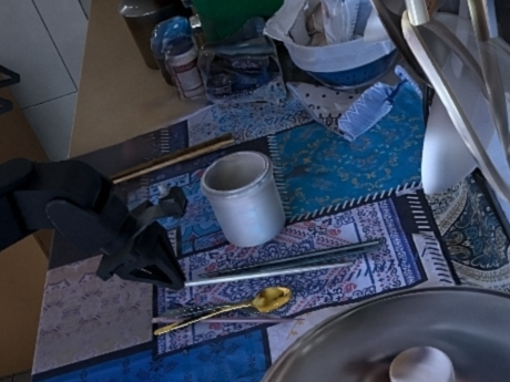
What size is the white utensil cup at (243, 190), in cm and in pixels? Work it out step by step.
Physical size ≈ 12.7 cm
Edges: (226, 155), (269, 241)
Apparent size = √((269 − 226)² + (241 − 155)²) = 96 px
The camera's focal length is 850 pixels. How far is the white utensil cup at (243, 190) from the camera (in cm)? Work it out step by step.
Distance = focal length × physical size / apparent size = 850 × 12.7 / 96 = 112.4 cm
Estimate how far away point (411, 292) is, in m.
0.598
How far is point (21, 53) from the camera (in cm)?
204.7
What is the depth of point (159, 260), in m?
1.015
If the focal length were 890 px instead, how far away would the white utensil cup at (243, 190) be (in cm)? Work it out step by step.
Distance = focal length × physical size / apparent size = 890 × 12.7 / 96 = 117.7 cm
